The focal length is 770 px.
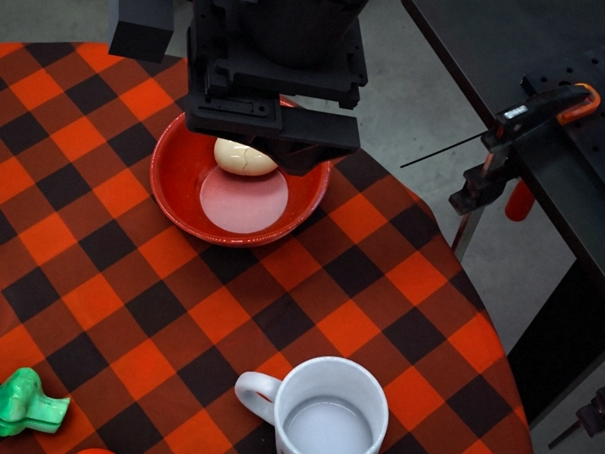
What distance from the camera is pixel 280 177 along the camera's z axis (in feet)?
2.492

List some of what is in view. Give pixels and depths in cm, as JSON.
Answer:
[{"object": "green broccoli", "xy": [23, 402], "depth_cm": 60.3}, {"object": "white mug", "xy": [312, 413], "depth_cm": 64.0}]

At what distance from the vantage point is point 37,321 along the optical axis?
0.684 m

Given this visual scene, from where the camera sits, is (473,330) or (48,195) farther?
(48,195)

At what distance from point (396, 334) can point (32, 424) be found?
0.312m

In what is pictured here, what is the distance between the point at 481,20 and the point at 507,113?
14.7 centimetres

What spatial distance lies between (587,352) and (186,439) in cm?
40.7

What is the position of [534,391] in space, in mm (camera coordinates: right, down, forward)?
(277, 197, 921)

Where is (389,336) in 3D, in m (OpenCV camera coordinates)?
(0.077, 0.097, 0.682)

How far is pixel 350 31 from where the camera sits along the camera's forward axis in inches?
17.68

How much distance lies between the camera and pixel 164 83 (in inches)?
32.10

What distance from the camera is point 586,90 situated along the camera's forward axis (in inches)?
24.35

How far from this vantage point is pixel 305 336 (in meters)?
0.681

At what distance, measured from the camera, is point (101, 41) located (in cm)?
181.0

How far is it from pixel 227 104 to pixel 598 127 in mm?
352

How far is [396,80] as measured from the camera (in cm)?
176.3

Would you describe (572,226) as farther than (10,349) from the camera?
No

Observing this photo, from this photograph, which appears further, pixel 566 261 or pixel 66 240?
pixel 566 261
